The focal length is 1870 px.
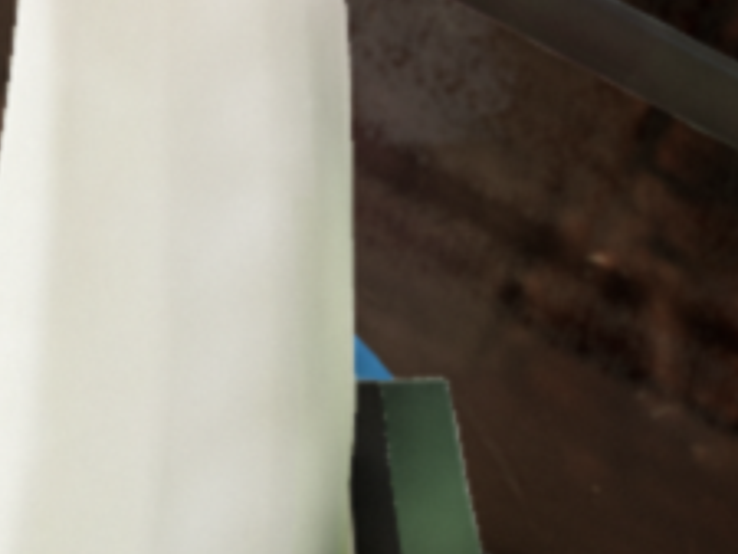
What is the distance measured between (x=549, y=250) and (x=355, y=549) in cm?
44.8

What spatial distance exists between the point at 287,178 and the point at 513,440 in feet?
1.465

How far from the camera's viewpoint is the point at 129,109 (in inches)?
4.04

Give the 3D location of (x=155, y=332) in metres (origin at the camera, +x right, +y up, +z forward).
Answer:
(-0.011, -0.003, 0.100)

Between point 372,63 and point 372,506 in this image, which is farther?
point 372,63

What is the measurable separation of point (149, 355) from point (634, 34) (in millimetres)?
314

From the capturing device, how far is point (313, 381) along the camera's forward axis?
10.2 cm

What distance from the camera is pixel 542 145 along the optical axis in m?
0.551

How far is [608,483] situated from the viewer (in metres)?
0.545

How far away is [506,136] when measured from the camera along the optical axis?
550mm

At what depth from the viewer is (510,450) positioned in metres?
0.543

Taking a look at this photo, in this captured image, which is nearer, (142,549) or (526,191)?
(142,549)

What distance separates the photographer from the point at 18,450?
100 millimetres

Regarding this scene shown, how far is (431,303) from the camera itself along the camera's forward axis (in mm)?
545

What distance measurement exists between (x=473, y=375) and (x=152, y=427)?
447mm

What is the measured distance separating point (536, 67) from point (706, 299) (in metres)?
0.084

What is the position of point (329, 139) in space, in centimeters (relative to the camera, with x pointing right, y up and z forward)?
(-0.2, 0.8, 10.7)

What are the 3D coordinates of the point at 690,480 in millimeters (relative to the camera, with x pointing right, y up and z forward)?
(93, -59, 547)

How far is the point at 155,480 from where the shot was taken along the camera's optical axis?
0.324 feet

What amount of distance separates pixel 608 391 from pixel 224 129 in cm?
45.3
